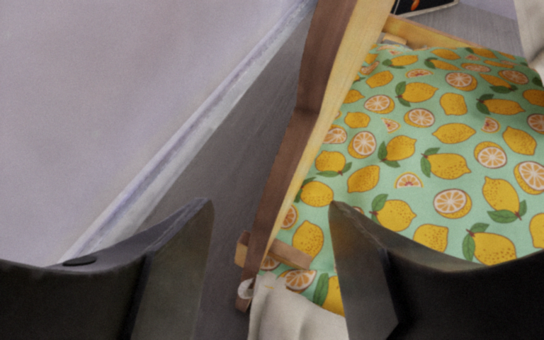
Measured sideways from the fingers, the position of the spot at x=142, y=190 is 13.7 centimetres left.
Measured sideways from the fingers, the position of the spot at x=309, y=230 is 2.3 centimetres right.
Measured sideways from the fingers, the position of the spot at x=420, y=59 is 12.2 centimetres right.
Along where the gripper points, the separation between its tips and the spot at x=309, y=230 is 1.7 centimetres.
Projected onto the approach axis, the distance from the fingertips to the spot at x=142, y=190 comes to 11.7 centimetres.
